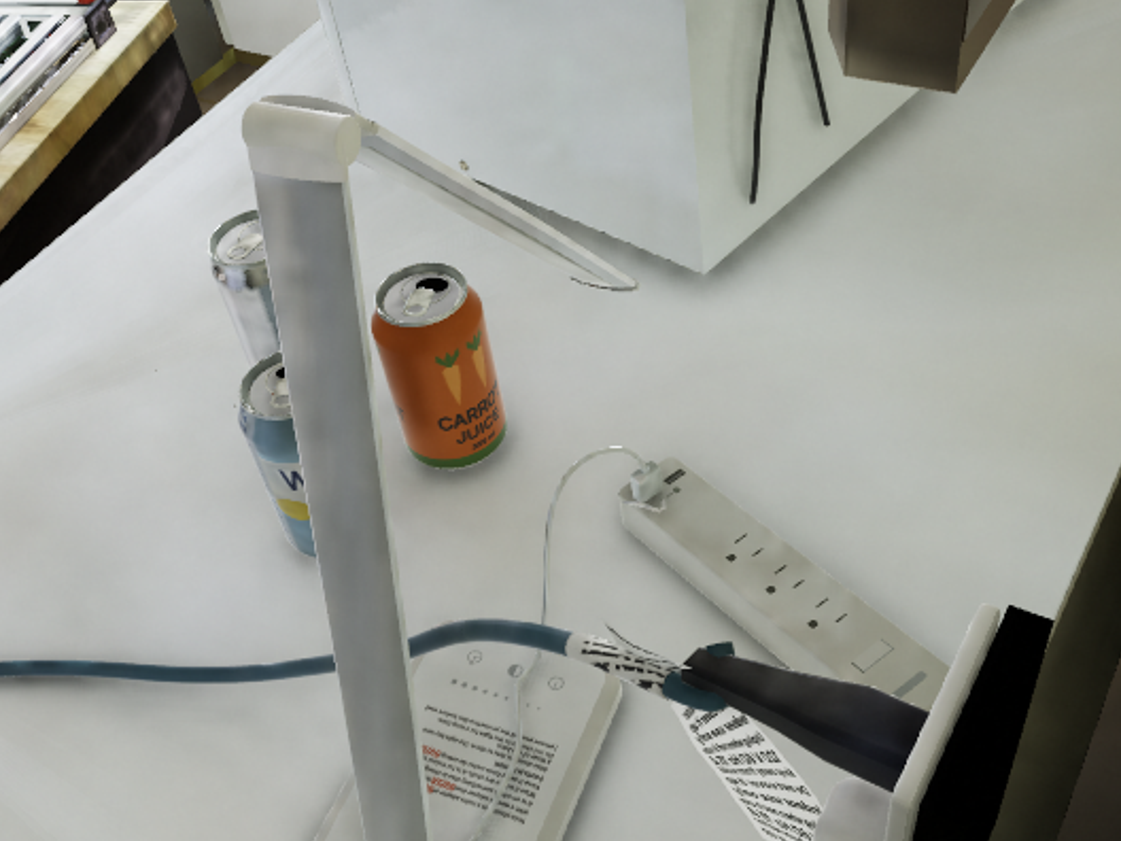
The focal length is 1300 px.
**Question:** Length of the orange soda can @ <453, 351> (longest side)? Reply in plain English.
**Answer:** It's about 5.0 in long.

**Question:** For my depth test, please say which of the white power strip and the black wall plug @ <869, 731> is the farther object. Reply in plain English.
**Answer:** My answer is the white power strip.

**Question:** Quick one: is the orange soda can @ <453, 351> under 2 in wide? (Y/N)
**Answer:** N

